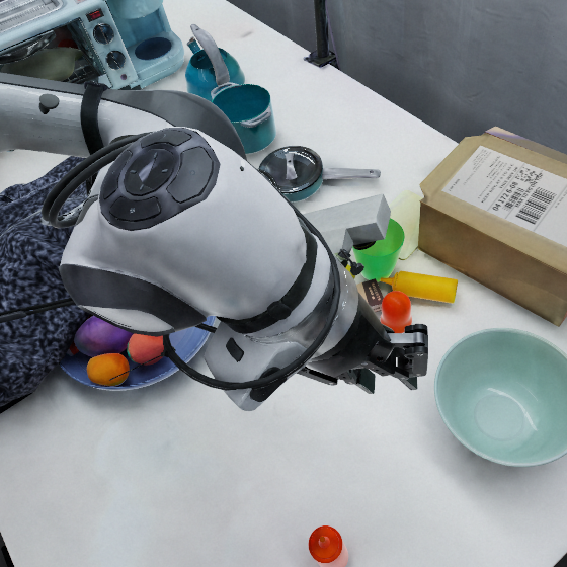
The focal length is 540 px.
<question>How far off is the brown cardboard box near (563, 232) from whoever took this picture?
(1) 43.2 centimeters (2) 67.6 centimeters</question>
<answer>(2)</answer>
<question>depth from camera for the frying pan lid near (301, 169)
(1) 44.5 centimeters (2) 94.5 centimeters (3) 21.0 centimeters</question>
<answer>(2)</answer>
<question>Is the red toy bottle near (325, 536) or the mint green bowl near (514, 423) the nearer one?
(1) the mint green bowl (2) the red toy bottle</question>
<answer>(2)</answer>
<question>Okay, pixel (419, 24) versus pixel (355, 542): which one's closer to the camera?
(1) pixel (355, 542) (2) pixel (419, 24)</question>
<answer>(1)</answer>
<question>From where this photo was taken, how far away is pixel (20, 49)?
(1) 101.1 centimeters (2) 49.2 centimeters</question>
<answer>(1)</answer>
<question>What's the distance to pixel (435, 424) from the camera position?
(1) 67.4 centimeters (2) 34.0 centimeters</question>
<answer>(1)</answer>
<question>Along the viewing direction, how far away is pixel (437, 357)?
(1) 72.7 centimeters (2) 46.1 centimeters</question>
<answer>(1)</answer>
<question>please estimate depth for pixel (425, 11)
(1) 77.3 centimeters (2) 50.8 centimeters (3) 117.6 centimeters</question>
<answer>(3)</answer>
